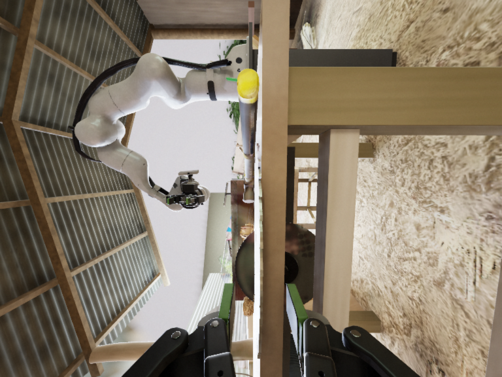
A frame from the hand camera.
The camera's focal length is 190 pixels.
hand move to the surface at (480, 67):
0.27 metres to the right, 0.22 metres up and 0.10 metres forward
the surface at (348, 273) vs the surface at (261, 304) gripper proximity:
the surface at (261, 304)
